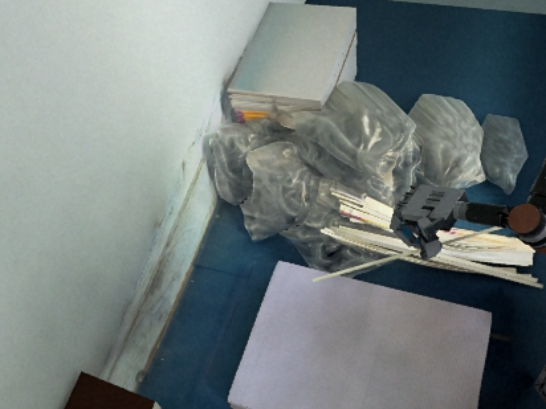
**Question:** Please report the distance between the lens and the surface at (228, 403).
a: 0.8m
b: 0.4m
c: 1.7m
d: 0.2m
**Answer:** c

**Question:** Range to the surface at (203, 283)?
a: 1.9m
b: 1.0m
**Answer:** a

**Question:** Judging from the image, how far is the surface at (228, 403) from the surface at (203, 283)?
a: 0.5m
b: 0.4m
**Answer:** b

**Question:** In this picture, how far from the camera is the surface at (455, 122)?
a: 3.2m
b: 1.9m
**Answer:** b

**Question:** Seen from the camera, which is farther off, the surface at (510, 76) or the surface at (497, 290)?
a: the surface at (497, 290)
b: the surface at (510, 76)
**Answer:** b

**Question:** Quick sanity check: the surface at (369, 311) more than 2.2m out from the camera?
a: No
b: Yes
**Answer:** a

